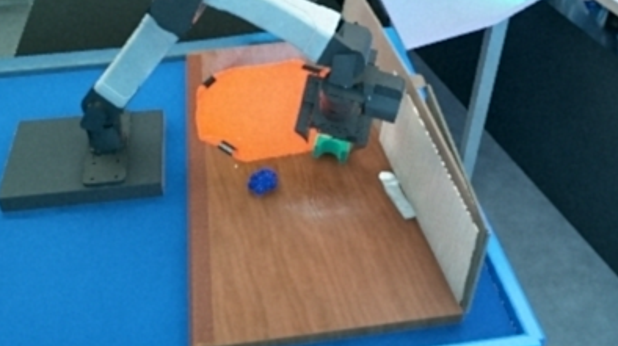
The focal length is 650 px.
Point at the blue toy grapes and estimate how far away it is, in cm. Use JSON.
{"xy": [262, 185], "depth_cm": 110.1}
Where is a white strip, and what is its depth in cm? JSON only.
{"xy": [397, 198], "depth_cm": 109.7}
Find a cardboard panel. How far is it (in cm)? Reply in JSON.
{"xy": [432, 113], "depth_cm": 103.9}
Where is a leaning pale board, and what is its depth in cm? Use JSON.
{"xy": [414, 157], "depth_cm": 105.6}
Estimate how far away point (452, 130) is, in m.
2.418
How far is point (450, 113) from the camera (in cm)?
249.8
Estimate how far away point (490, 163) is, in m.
2.281
